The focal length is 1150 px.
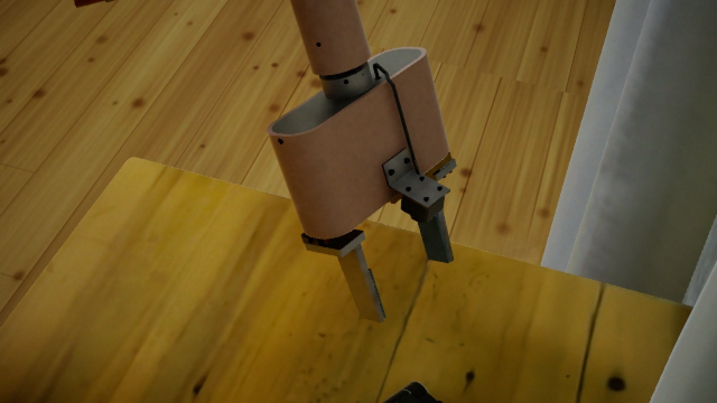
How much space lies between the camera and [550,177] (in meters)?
2.012

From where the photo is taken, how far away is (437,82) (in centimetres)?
219.8

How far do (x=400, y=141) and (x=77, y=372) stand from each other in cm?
30.0

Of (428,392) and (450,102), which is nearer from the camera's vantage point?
(428,392)

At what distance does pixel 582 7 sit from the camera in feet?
8.101

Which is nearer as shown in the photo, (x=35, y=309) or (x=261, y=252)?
(x=35, y=309)

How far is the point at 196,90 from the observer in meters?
2.098

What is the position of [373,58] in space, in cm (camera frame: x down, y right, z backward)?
(-10.7, 1.1, -86.4)

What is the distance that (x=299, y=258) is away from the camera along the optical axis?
991 mm

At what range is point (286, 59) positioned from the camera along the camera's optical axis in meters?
2.202

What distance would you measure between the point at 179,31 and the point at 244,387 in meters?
1.462

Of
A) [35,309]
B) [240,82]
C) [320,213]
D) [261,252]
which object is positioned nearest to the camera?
[320,213]

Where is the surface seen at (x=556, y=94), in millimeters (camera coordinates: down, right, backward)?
(-205, 379, -2208)

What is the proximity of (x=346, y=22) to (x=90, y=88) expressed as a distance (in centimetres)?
137.3

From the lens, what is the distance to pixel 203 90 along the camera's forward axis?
210.0 centimetres

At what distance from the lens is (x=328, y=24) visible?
2.548 ft

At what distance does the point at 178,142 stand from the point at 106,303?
3.514 feet

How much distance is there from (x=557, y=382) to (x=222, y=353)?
0.266 metres

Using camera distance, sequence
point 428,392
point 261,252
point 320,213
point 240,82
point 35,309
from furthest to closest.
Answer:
1. point 240,82
2. point 261,252
3. point 35,309
4. point 428,392
5. point 320,213

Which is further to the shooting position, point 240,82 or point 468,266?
point 240,82

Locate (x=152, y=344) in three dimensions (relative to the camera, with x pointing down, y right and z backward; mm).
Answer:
(112, -161, -901)

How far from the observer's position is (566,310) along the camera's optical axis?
38.44 inches
